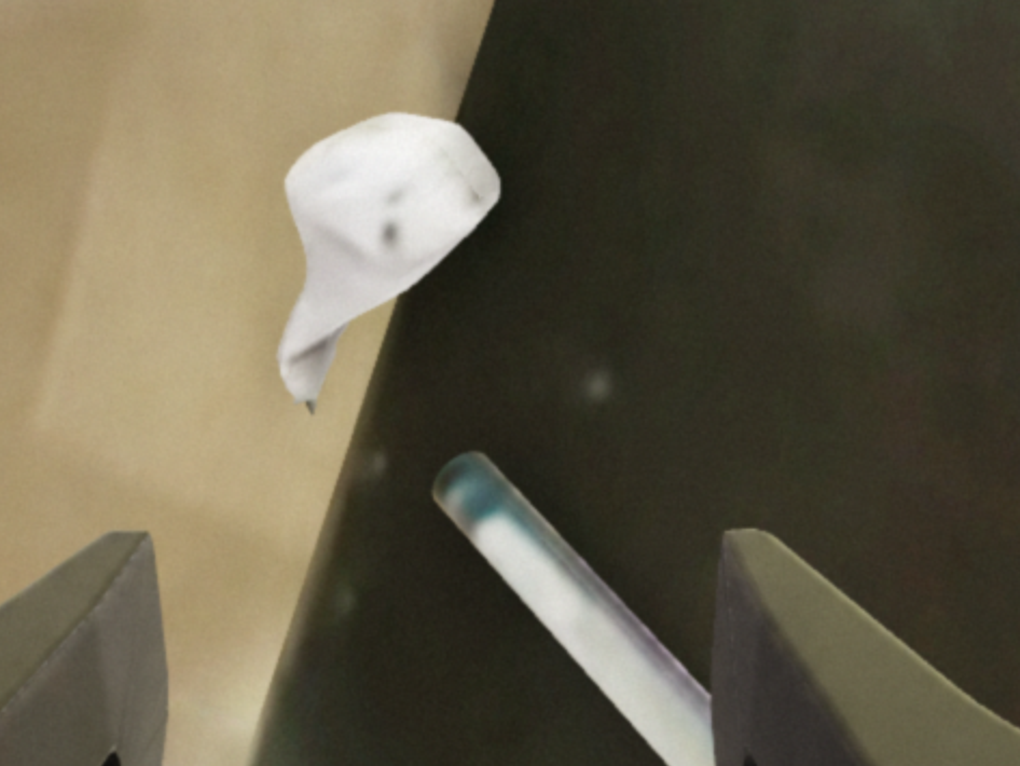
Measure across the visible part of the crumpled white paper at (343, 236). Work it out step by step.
Actual size: about 2.3 cm
Endpoints: (284, 185), (405, 289)
Size in the image = sqrt((405 - 284)^2 + (289 - 185)^2) = 160 px
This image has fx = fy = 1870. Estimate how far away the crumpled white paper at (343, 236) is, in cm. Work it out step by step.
Depth = focal length * actual size / size in the image = 1870 * 2.3 / 160 = 26.9 cm
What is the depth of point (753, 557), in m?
0.110
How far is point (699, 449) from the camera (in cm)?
24.0
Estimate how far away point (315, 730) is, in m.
0.257
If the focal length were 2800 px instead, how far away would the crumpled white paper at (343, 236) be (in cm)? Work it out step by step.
Depth = focal length * actual size / size in the image = 2800 * 2.3 / 160 = 40.2 cm
